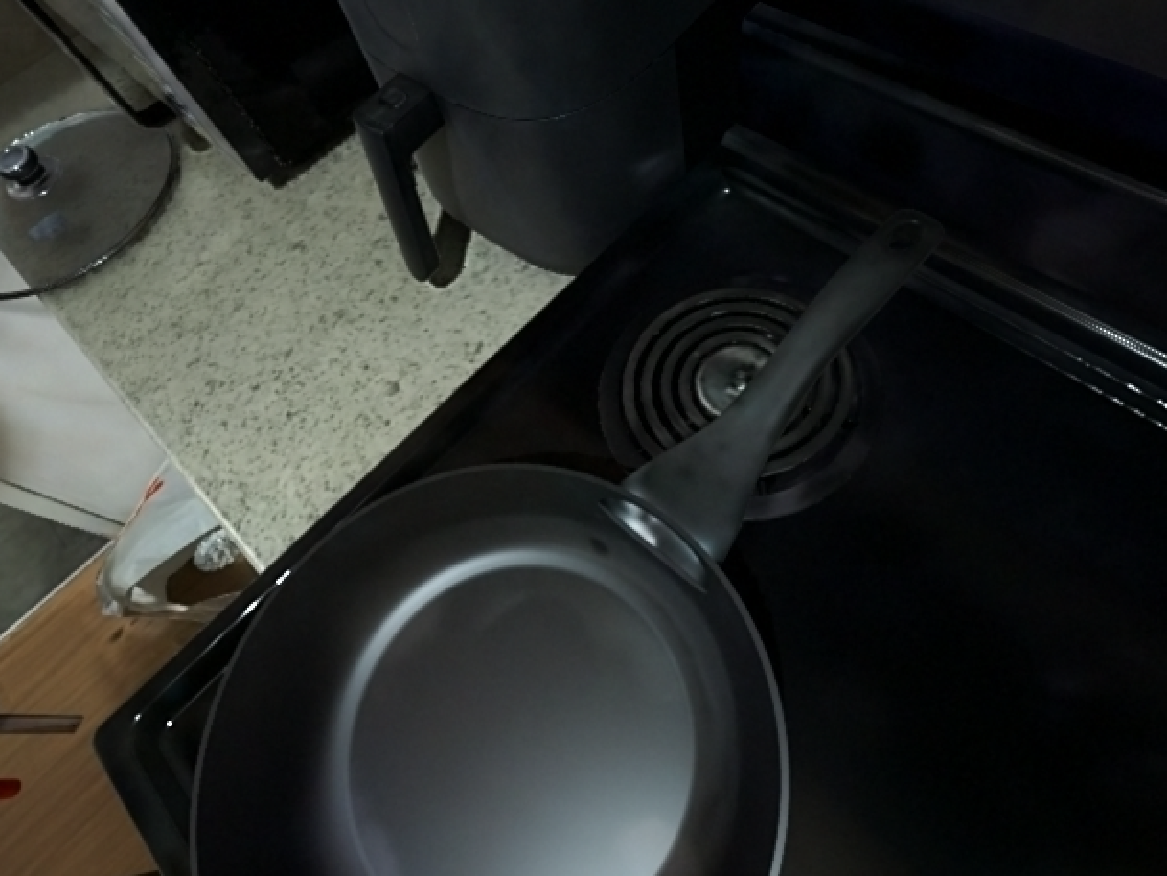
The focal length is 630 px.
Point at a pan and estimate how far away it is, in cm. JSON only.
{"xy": [594, 696], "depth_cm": 32.8}
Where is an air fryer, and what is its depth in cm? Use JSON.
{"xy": [568, 165], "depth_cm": 41.3}
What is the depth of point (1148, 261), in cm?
33.5
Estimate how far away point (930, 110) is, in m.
0.359
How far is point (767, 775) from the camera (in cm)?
25.8
